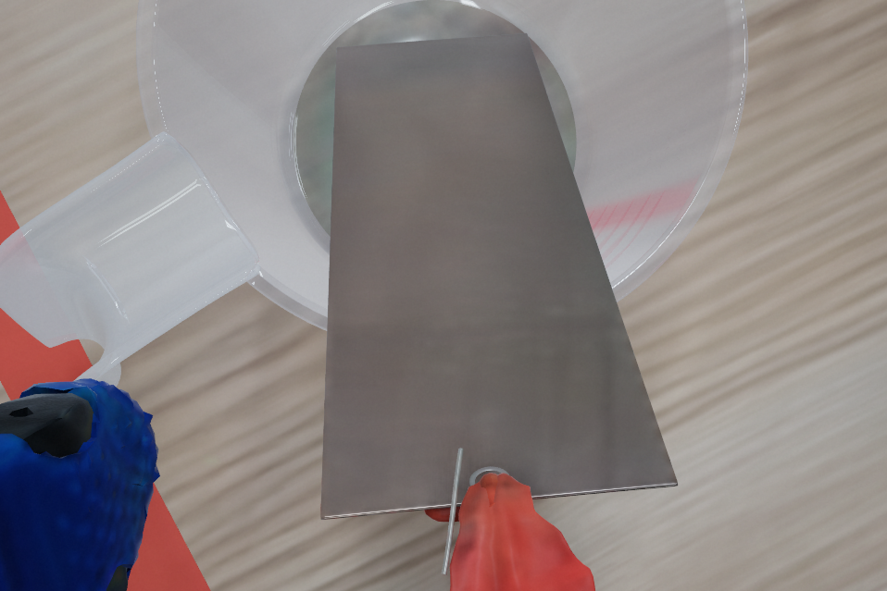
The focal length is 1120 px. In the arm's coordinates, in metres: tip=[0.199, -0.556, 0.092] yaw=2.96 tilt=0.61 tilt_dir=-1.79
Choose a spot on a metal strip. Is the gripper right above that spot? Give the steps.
Metal strip: pixel (530, 341)
Where the gripper would land: (491, 350)
Error right in the image ≈ 0.006 m
Error up in the image ≈ 0.001 m
Image right, in the arm's axes = (cos(yaw), sin(yaw)) = (cos(2.96), sin(2.96)) = (-0.984, 0.181)
Image up, in the arm's axes = (-sin(yaw), cos(yaw)) = (-0.181, -0.984)
Move = error right × image right + error up × image up = 0.006 × (-0.984, 0.181) + 0.001 × (-0.181, -0.984) = (-0.006, 0.000) m
Goal = tip + move = (0.199, -0.556) + (-0.006, 0.000) = (0.193, -0.556) m
Distance to move = √((-0.006)² + 0.000²) = 0.006 m
Lined up (within 0.02 m)? 0.006 < 0.02, so yes
